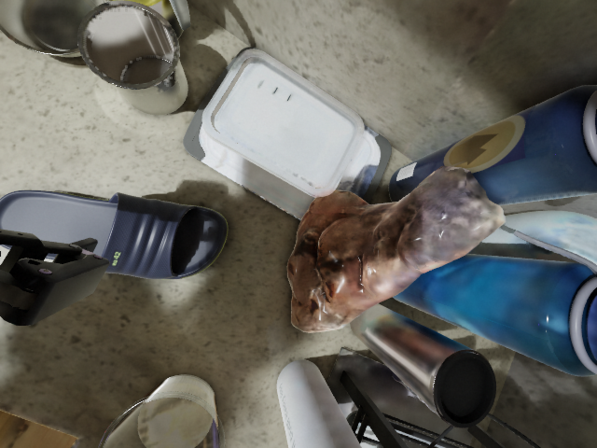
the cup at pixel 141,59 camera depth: 35 cm
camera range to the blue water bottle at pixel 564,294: 19 cm
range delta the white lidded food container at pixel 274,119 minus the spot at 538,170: 17 cm
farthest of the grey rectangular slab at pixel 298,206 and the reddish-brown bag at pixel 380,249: the grey rectangular slab
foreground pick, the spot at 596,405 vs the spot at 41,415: the spot at 41,415
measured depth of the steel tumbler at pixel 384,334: 31 cm
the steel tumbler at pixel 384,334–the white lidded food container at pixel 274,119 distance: 35 cm
